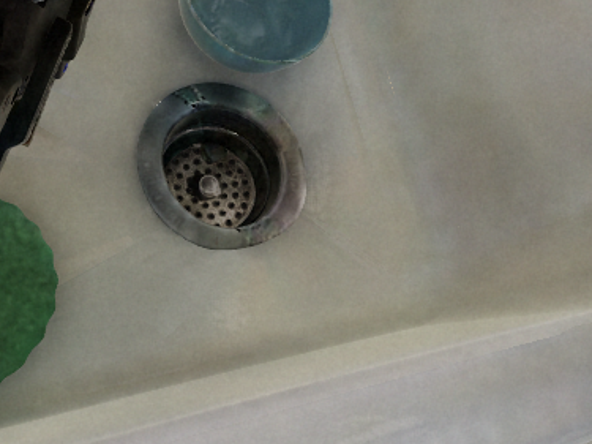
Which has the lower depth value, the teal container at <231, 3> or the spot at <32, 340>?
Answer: the spot at <32, 340>
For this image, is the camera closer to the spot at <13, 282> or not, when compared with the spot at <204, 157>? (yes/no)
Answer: yes
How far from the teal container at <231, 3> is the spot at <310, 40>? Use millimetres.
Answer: 64 millimetres
